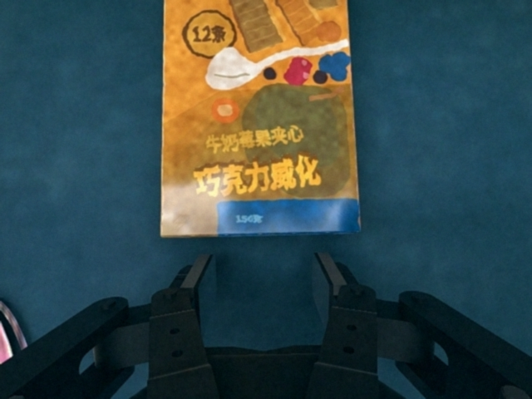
In the wrist cam view, is the surface at (396, 217) up or down from where the gripper points, and by how much? Give it in cm. Reply in plain English.
Should be 2.3 cm up.
In the wrist cam view, is the flat golden-brown box at (288, 117) up or down from where the gripper points, and by how much? Give it in cm. Reply in plain English.
Should be 7.2 cm up.
In the wrist cam view, is the surface at (530, 119) up or down from where the gripper points, and by how much? Give it in cm. Reply in plain English.
Should be 7.3 cm up.
